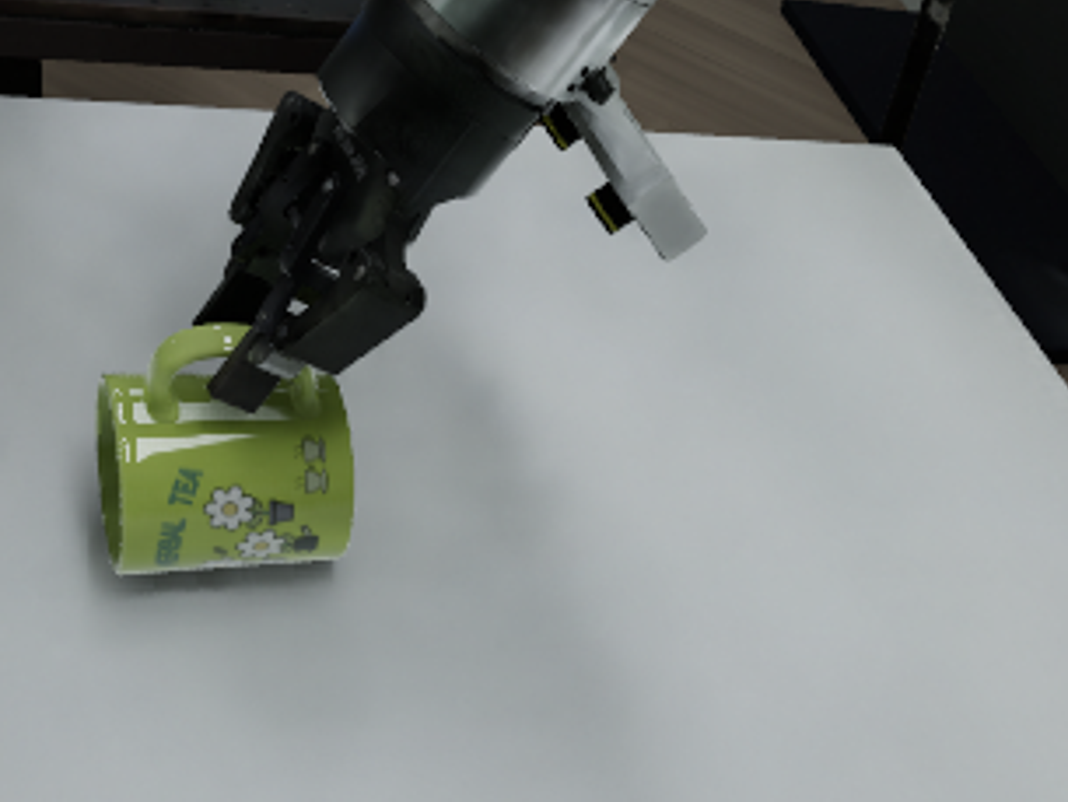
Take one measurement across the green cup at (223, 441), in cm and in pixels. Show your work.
True span ≈ 10.7 cm
Edge pixels: (215, 322), (233, 566)
Span in the image = √((233 - 215)² + (566 - 322)²) = 245 px
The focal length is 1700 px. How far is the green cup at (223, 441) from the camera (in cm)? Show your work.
Depth = focal length · true span / span in the image = 1700 · 10.7 / 245 = 74.2 cm
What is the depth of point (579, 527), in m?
0.837
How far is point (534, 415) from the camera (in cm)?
89.3
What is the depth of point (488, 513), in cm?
82.9
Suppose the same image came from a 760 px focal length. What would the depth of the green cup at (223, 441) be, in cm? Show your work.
Depth = focal length · true span / span in the image = 760 · 10.7 / 245 = 33.2 cm
